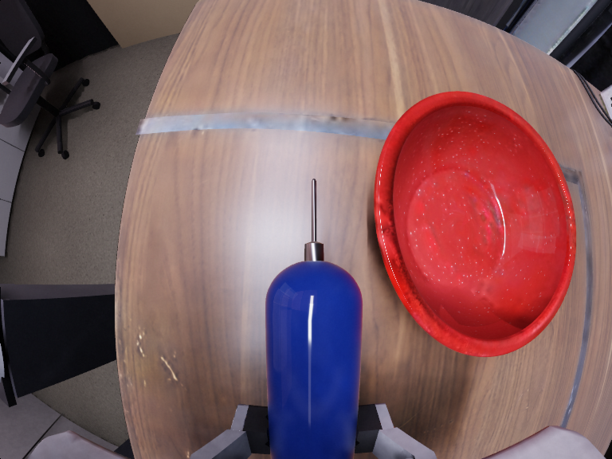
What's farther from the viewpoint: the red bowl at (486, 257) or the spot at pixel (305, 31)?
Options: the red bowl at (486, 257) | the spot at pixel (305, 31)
the spot at pixel (305, 31)
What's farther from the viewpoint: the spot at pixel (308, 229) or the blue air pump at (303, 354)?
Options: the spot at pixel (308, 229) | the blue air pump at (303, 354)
the spot at pixel (308, 229)
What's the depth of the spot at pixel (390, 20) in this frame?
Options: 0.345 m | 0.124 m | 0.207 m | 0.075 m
0.207 m
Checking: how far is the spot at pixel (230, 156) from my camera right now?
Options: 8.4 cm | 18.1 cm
18.1 cm
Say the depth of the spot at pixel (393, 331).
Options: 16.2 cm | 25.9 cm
16.2 cm
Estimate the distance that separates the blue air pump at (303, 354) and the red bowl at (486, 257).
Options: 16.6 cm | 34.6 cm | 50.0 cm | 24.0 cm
16.6 cm
